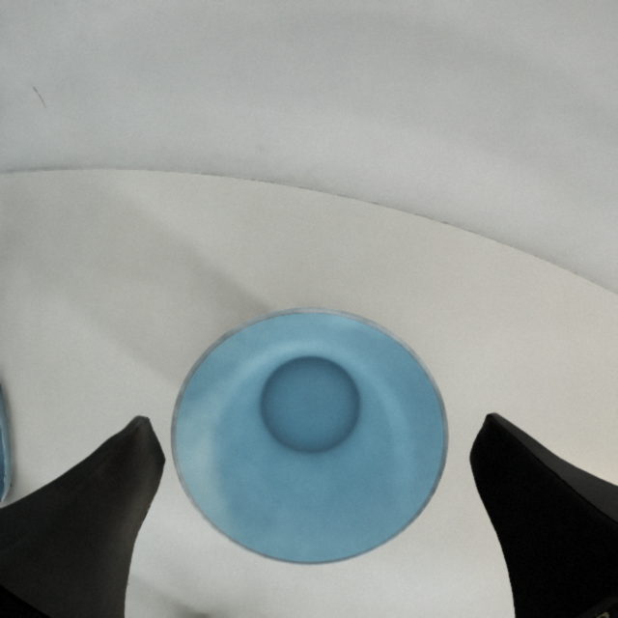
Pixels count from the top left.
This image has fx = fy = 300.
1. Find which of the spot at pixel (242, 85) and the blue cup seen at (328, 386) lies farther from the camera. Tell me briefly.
the blue cup seen at (328, 386)
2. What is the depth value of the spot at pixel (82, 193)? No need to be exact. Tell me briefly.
Roughly 18 cm from the viewpoint.
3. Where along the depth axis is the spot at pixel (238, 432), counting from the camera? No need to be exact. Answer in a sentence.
The camera is 12 cm from the spot at pixel (238, 432).
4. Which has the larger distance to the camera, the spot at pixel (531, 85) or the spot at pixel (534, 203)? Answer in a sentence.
The spot at pixel (534, 203) sits farther back.
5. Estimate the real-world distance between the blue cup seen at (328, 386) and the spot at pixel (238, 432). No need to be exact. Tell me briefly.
Roughly 5 cm in a straight line.
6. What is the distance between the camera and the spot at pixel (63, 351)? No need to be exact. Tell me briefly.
Around 16 cm.
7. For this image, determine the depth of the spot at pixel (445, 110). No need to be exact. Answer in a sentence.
The depth is 9 cm.
